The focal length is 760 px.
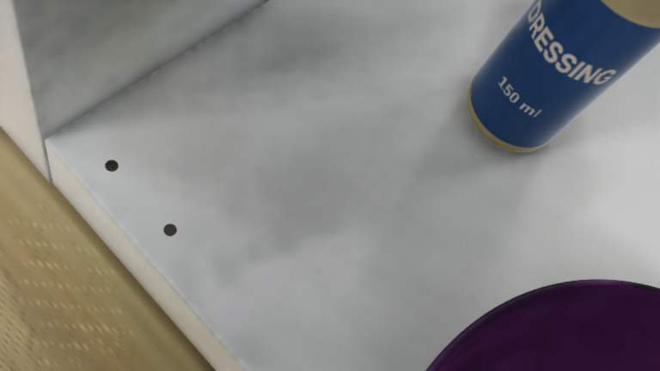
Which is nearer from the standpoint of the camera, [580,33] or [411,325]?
[580,33]

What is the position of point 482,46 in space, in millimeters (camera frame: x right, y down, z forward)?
(67, -61, 335)

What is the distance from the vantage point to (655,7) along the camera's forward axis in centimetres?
22.6

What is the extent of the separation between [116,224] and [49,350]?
56 mm

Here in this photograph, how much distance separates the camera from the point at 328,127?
29.9cm

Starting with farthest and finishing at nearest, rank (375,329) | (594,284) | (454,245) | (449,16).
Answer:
1. (449,16)
2. (454,245)
3. (375,329)
4. (594,284)

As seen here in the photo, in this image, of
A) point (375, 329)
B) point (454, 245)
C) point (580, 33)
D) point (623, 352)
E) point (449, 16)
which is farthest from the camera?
point (449, 16)

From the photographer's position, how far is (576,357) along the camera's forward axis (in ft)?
0.73

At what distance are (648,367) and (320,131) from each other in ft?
0.47

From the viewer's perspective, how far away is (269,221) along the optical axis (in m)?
0.28

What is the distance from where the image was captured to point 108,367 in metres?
0.28

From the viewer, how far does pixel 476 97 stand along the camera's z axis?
12.08 inches

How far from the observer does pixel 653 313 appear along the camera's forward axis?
20.6cm

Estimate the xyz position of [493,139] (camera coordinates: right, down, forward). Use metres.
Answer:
(0.067, -0.019, 0.309)

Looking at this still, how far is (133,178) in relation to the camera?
0.27 metres

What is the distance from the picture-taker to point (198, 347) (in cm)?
28.5

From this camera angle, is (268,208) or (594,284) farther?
(268,208)

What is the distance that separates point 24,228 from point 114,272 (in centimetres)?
3.9

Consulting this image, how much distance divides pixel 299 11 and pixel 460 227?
11.2cm

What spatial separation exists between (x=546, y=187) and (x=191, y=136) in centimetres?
14.5

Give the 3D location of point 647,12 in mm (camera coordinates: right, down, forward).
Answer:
(95, -52, 228)

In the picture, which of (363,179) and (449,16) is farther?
(449,16)

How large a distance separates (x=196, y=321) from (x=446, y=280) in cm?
9.3
